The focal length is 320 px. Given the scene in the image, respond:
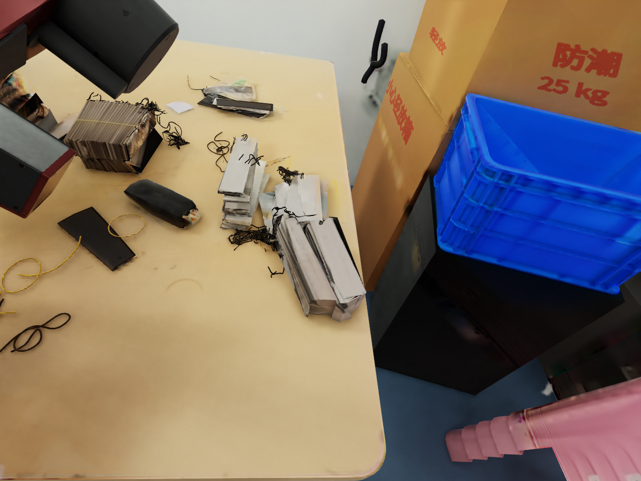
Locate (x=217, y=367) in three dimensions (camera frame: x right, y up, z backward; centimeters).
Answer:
(-11.7, -14.3, -36.3)

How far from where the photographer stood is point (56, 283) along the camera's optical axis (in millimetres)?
404

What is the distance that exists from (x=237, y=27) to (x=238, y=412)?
1.380m

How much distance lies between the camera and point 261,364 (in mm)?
372

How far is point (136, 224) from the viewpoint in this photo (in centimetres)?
48.3

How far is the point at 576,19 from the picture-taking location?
2.122ft

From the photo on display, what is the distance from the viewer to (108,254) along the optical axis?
1.435 ft

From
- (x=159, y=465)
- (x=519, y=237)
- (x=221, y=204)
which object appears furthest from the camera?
(x=519, y=237)

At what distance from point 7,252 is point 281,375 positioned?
39.6 centimetres

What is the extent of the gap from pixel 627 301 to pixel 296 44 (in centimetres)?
144.4

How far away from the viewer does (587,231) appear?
586 mm

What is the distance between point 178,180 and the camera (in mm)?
562

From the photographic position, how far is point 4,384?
0.324m

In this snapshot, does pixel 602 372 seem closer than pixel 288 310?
No

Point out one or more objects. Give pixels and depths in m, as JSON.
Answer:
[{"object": "blue plastic crate", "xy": [561, 222], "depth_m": 0.593}]

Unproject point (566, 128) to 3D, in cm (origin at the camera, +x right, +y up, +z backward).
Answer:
(55.9, 25.4, -72.9)

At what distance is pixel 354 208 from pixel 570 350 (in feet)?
3.306

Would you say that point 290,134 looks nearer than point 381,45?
Yes
